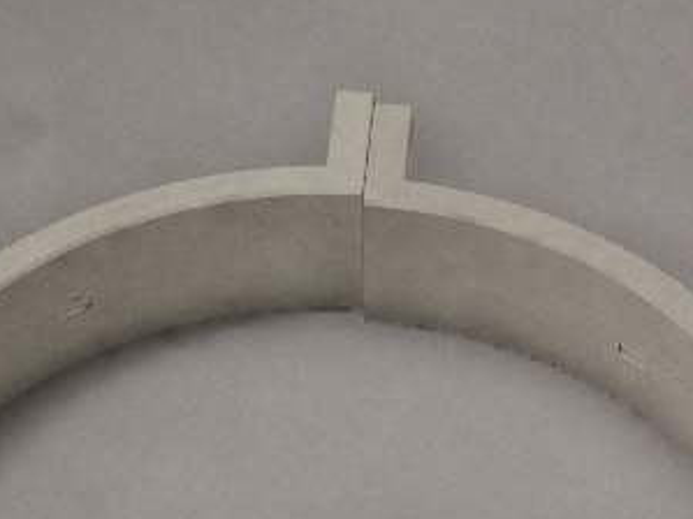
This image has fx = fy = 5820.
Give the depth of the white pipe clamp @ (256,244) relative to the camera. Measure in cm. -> Roughly 71.4 centimeters.
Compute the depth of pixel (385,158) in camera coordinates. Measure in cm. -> Roughly 71.3 centimeters.
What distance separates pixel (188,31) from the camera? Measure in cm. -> Roughly 76.1 centimeters.
